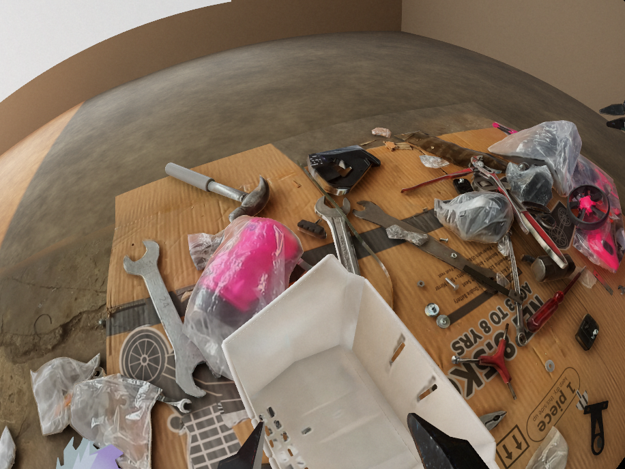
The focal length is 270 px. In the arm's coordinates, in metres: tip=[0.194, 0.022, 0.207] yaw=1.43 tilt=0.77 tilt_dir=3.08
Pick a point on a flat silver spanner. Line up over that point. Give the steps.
Flat silver spanner: at (158, 297)
Spot straight below the gripper: (329, 427)
Offset right in the image ≈ -0.226 m
Offset up in the image ≈ 0.156 m
Image right, in the arm's axes = (cos(yaw), sin(yaw)) = (cos(1.43), sin(1.43)) = (0.140, 0.990)
Image up, in the arm's axes = (-sin(yaw), cos(yaw)) = (-0.990, 0.140)
Move = offset right × image right + offset up × image up = -0.226 × (0.140, 0.990) + 0.156 × (-0.990, 0.140) = (-0.186, -0.202) m
New position = tip + move = (0.194, 0.022) + (-0.186, -0.202) = (0.008, -0.180) m
Distance to move = √((-0.186)² + (-0.202)²) = 0.275 m
Lined up before the move (within 0.02 m)? 0.275 ≥ 0.02, so no
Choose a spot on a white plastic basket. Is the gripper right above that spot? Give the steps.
White plastic basket: at (364, 440)
Spot straight below the gripper: (329, 427)
Offset right in the image ≈ 0.033 m
Offset up in the image ≈ -0.017 m
Image right, in the arm's axes = (cos(yaw), sin(yaw)) = (cos(1.43), sin(1.43)) = (0.140, 0.990)
Image up, in the arm's axes = (-sin(yaw), cos(yaw)) = (-0.990, 0.140)
Move = offset right × image right + offset up × image up = 0.033 × (0.140, 0.990) + (-0.017) × (-0.990, 0.140) = (0.021, 0.030) m
New position = tip + move = (0.194, 0.022) + (0.021, 0.030) = (0.215, 0.052) m
Distance to move = √(0.021² + 0.030²) = 0.037 m
Lined up (within 0.02 m)? 0.037 ≥ 0.02, so no
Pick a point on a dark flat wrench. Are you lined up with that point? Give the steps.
Dark flat wrench: at (372, 211)
Spot straight below the gripper: (329, 427)
Offset right in the image ≈ 0.090 m
Offset up in the image ≈ 0.312 m
Image right, in the arm's axes = (cos(yaw), sin(yaw)) = (cos(1.43), sin(1.43)) = (0.140, 0.990)
Image up, in the arm's axes = (-sin(yaw), cos(yaw)) = (-0.990, 0.140)
Move = offset right × image right + offset up × image up = 0.090 × (0.140, 0.990) + 0.312 × (-0.990, 0.140) = (-0.296, 0.133) m
New position = tip + move = (0.194, 0.022) + (-0.296, 0.133) = (-0.102, 0.155) m
Distance to move = √((-0.296)² + 0.133²) = 0.325 m
Lined up (within 0.02 m)? 0.325 ≥ 0.02, so no
